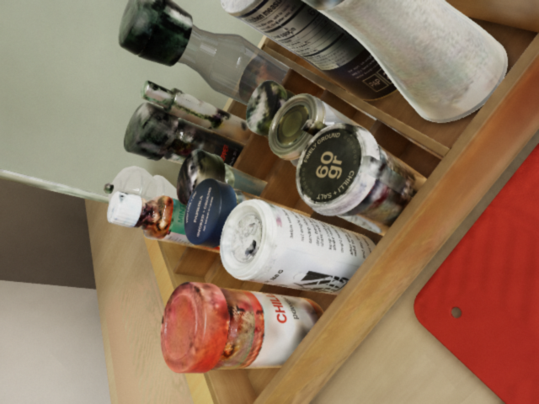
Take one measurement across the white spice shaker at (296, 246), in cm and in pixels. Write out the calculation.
Actual span ~ 4.7 cm
Endpoints: (283, 286), (306, 216)
Span in pixels = sqrt((306 - 283)**2 + (286 - 216)**2) = 74 px
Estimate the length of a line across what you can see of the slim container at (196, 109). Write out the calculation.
Actual span ~ 2.3 cm
Endpoints: (191, 122), (201, 100)
Span in pixels = sqrt((201 - 191)**2 + (122 - 100)**2) = 24 px
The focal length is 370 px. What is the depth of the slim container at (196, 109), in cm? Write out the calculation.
Depth = focal length * actual span / span in pixels = 370 * 2.3 / 24 = 35.5 cm
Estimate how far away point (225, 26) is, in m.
0.472
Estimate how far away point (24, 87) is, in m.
0.415
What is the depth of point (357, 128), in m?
0.209
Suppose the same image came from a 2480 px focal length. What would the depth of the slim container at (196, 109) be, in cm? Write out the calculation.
Depth = focal length * actual span / span in pixels = 2480 * 2.3 / 24 = 237.7 cm
